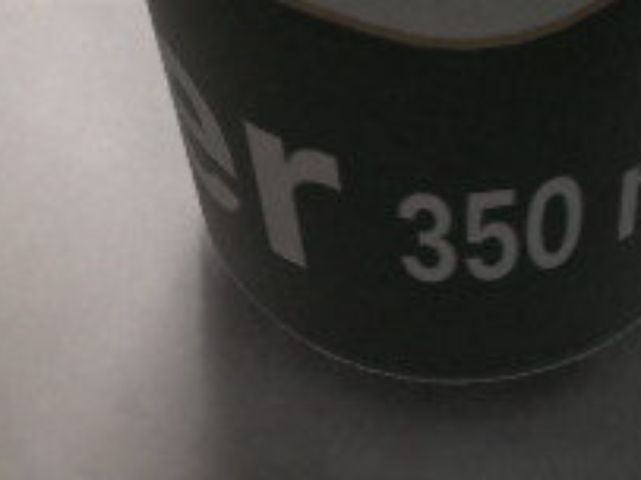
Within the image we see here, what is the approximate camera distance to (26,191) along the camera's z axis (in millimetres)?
196

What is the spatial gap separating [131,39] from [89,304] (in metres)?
0.038

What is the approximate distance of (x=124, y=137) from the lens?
0.199 m

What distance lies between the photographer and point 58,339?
185 mm

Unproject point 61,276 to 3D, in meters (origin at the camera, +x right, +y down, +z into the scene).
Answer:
(-0.029, 0.004, 0.189)

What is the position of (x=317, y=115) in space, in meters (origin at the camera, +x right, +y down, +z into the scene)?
(0.000, -0.010, 0.136)

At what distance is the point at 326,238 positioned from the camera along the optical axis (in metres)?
0.152

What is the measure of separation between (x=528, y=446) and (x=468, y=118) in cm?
5.1

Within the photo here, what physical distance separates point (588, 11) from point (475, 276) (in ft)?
0.113

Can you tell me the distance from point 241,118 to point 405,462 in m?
0.047

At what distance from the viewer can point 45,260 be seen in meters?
0.191

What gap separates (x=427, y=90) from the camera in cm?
12.9

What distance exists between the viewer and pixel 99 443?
177mm

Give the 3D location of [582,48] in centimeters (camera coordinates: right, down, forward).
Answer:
(2.0, -1.5, 12.8)

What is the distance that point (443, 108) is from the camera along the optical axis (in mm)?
131

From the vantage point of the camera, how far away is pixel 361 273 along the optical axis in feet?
0.506
